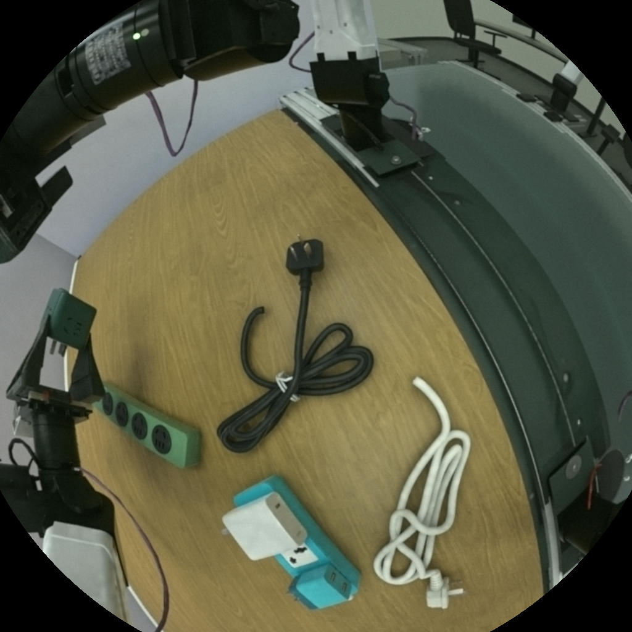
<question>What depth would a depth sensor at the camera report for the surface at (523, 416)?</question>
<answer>approximately 17.2 cm</answer>
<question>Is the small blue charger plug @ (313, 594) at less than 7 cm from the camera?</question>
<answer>no</answer>
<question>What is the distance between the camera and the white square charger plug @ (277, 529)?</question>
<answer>approximately 14.5 cm</answer>
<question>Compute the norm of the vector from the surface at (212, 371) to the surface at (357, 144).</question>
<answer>approximately 36.6 cm</answer>
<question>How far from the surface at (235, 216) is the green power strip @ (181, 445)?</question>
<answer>approximately 30.7 cm</answer>
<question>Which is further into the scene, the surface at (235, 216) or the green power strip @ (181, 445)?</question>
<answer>the surface at (235, 216)</answer>
